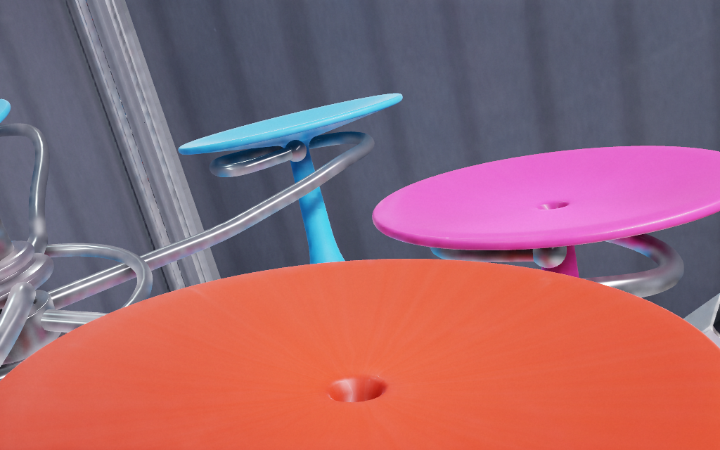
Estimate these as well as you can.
Q: How far is the metal wine glass rack at (x=24, y=318) from me, looking through this camera?
A. 58 mm
B. 29 mm
C. 117 mm
A: C.
Q: How much distance separates the camera from the pink wine glass at (x=602, y=211)?
A. 68 mm
B. 132 mm
A: B.
Q: please estimate depth for the blue wine glass at (x=319, y=116)
A. 447 mm
B. 255 mm
A: B.
Q: How far from the camera would you say the point at (x=358, y=36) is?
A. 309 mm
B. 532 mm
A: B.
Q: How far away from the viewer does the point at (x=696, y=179) sit?
A. 136 mm
B. 67 mm
A: A.
Q: Pick the nearer of the point at (x=368, y=171) and the point at (x=415, y=303).
A. the point at (x=415, y=303)
B. the point at (x=368, y=171)
A: A.
Q: Work out which of the point at (x=79, y=24) and the point at (x=709, y=21) is closer to the camera.
A. the point at (x=79, y=24)
B. the point at (x=709, y=21)
A: B.
Q: distance camera the point at (x=486, y=229)
A. 74 mm
B. 127 mm
C. 43 mm
A: B.
